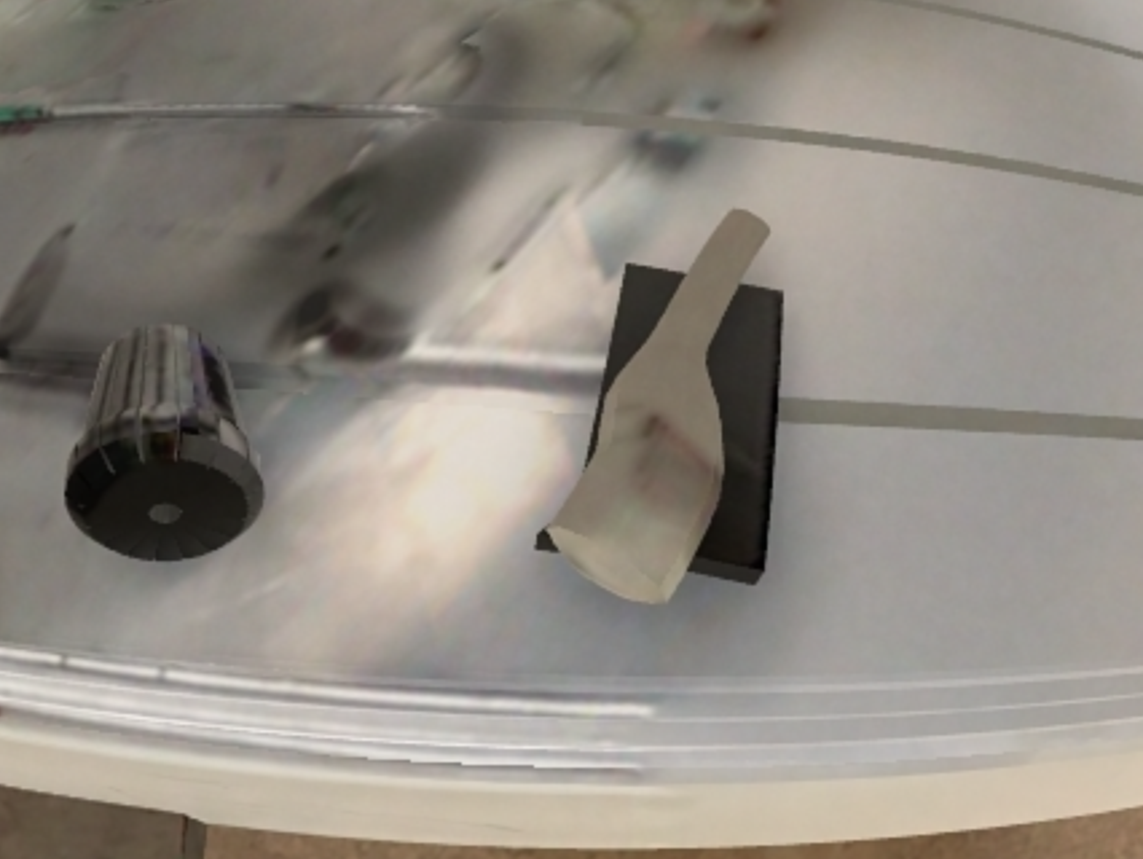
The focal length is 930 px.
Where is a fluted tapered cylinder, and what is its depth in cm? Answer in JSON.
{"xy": [138, 457], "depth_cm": 20.7}
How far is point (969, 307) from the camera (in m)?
0.294
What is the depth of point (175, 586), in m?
0.244
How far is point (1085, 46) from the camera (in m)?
0.393
